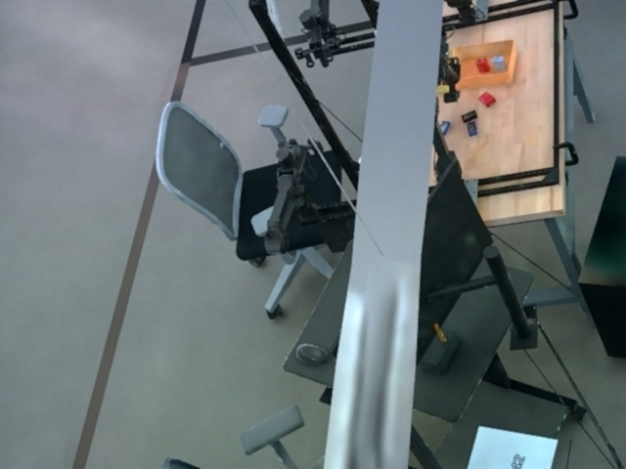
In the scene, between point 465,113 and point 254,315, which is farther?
point 254,315

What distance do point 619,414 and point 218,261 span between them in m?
2.19

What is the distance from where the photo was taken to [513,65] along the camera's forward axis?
4.85 metres

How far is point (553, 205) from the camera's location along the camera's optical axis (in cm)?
439.4

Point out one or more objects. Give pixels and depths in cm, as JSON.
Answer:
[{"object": "chair", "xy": [259, 436], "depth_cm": 431.9}]

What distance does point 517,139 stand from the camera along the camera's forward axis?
464.4 centimetres

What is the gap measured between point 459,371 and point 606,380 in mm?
1128

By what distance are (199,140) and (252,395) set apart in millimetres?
1163

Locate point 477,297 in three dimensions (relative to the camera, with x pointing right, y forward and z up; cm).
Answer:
(55.2, 412.0, -21.1)

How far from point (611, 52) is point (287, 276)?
6.192 feet

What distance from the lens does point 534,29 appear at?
4.95 meters

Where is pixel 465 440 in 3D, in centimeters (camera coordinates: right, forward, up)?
(59.6, 481.6, -80.6)

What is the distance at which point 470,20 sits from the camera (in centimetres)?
509.8

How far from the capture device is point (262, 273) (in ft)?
19.38

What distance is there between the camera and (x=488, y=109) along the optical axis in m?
4.79

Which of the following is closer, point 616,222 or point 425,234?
point 425,234

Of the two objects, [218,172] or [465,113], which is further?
[218,172]

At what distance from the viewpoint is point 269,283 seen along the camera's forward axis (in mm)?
5850
